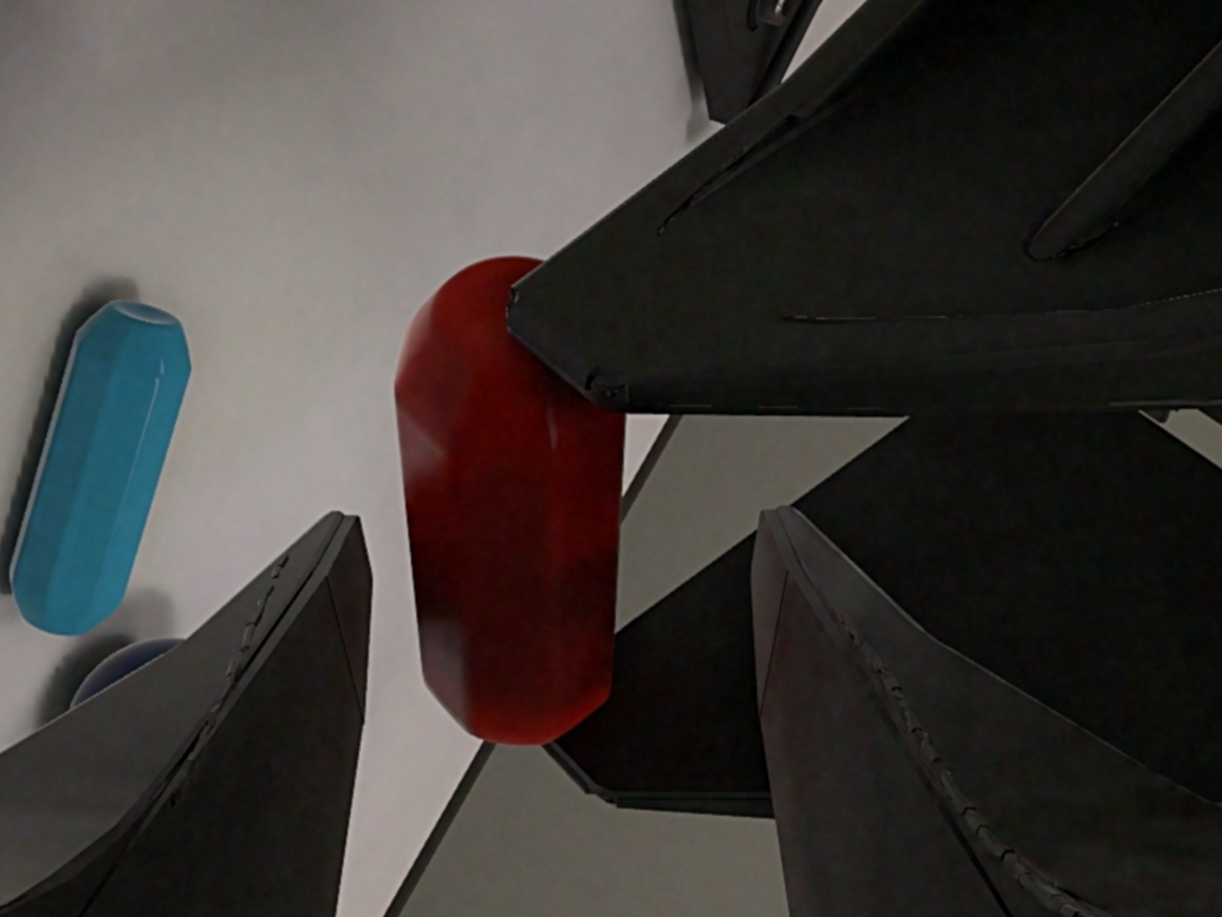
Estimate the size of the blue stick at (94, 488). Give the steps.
True span: about 5.2 cm
Endpoints: (53, 633), (147, 305)
Apparent span = sqrt((147 - 53)^2 + (633 - 305)^2) = 341 px
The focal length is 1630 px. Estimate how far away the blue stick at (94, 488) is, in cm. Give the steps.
Distance from the camera = focal length * true span / apparent span = 1630 * 5.2 / 341 = 24.9 cm
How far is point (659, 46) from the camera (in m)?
0.401
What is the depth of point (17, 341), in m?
0.237
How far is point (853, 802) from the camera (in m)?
0.104
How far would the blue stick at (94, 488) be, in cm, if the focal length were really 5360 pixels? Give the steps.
Distance from the camera = focal length * true span / apparent span = 5360 * 5.2 / 341 = 81.7 cm
